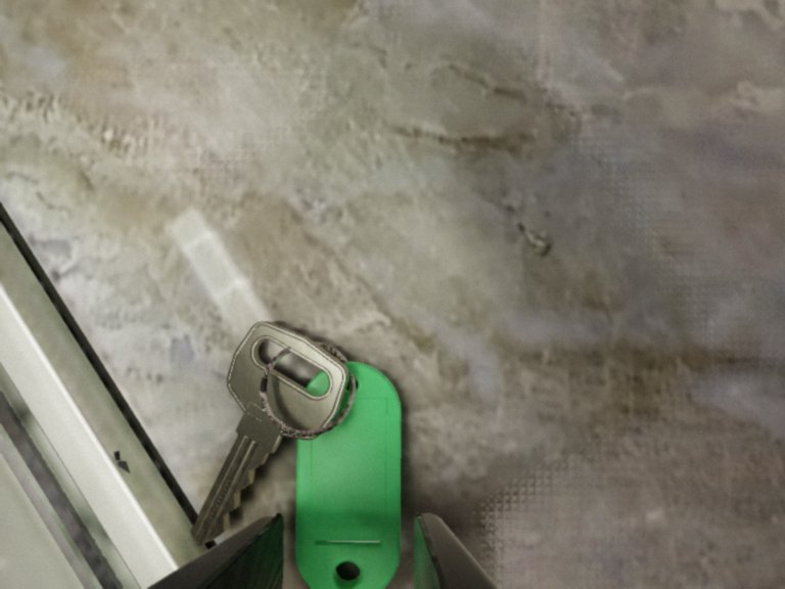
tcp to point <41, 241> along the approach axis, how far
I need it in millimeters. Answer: 18 mm
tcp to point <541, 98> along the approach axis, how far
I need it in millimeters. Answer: 21 mm
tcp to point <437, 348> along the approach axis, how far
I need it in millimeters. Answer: 14 mm
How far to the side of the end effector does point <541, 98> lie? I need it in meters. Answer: 0.043 m to the right
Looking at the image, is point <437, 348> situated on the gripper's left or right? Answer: right
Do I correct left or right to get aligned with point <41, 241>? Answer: left
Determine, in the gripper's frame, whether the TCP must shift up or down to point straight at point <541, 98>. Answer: up
